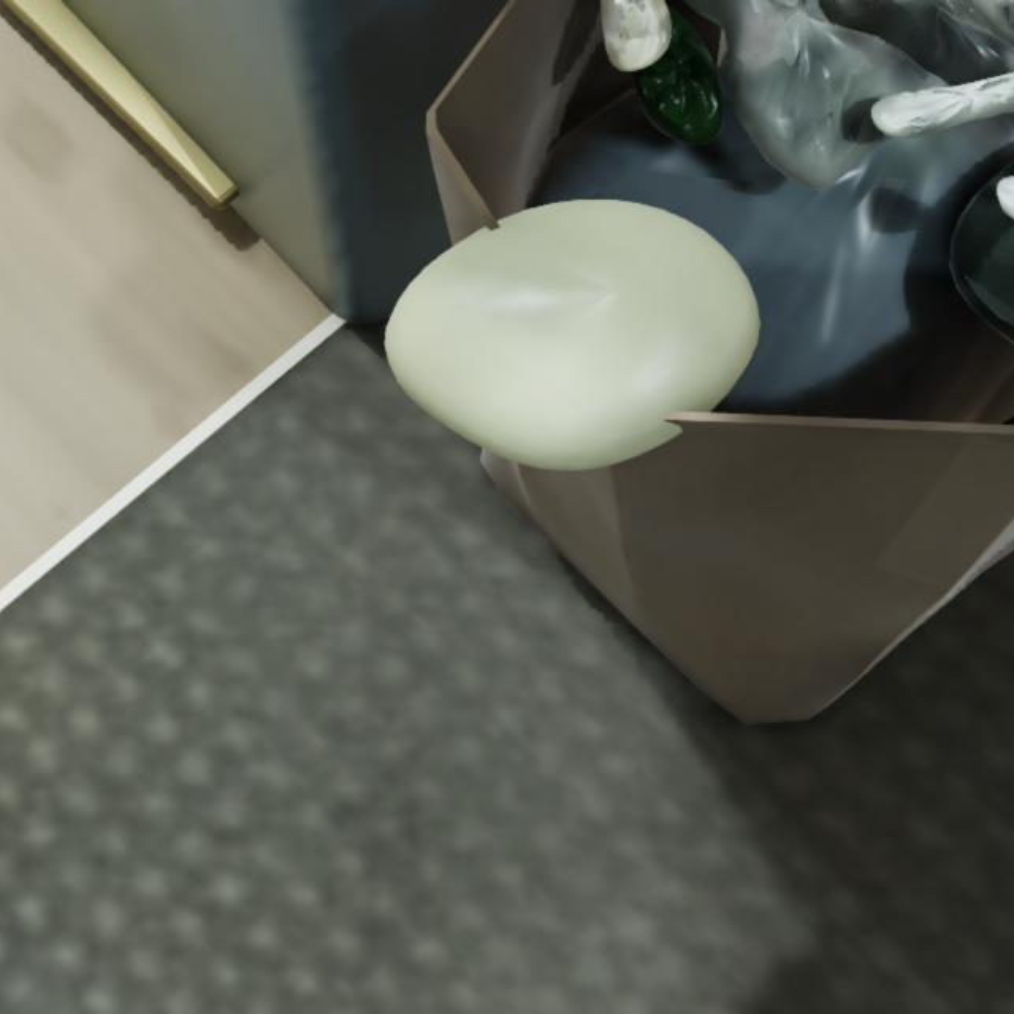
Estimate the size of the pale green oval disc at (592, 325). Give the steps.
True size: about 9.9 cm
Endpoints: (424, 409), (731, 256)
Size in pixels = sqrt((731 - 424)^2 + (409 - 256)^2) = 343 px
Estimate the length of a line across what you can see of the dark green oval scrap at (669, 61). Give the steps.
True size: about 2.8 cm
Endpoints: (633, 85), (701, 41)
Size in pixels = sqrt((701 - 633)^2 + (85 - 41)^2) = 81 px
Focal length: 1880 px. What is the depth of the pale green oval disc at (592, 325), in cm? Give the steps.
Depth = focal length * true size / size in pixels = 1880 * 9.9 / 343 = 54.3 cm
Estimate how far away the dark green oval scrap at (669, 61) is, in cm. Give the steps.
Depth = focal length * true size / size in pixels = 1880 * 2.8 / 81 = 65.0 cm
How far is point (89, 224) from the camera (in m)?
1.021
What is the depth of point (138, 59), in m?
0.974
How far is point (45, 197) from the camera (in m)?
1.030
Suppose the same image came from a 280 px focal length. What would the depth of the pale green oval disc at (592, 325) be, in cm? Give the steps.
Depth = focal length * true size / size in pixels = 280 * 9.9 / 343 = 8.1 cm
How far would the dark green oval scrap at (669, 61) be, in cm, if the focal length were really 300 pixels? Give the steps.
Depth = focal length * true size / size in pixels = 300 * 2.8 / 81 = 10.4 cm
